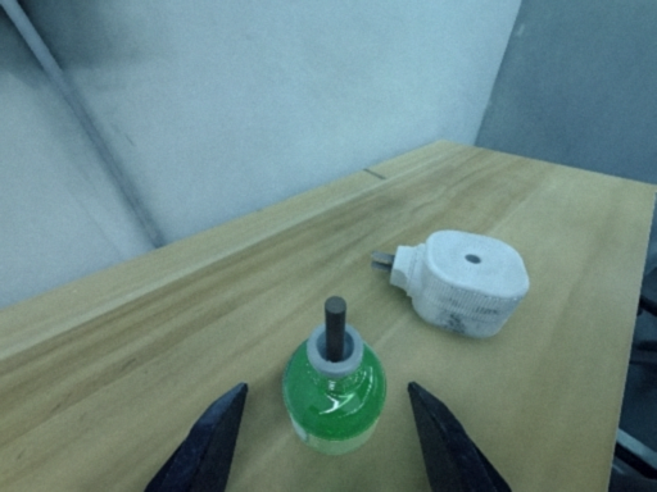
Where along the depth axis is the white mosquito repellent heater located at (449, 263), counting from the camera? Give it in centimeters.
About 14.2 centimeters
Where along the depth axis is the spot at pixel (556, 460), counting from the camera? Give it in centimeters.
About 10.6 centimeters
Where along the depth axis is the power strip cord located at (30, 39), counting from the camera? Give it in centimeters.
About 12.9 centimeters
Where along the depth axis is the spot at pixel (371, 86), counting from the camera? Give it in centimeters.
About 32.4 centimeters
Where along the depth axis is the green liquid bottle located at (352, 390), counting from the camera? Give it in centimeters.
About 9.5 centimeters
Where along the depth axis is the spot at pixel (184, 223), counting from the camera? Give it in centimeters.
About 24.3 centimeters
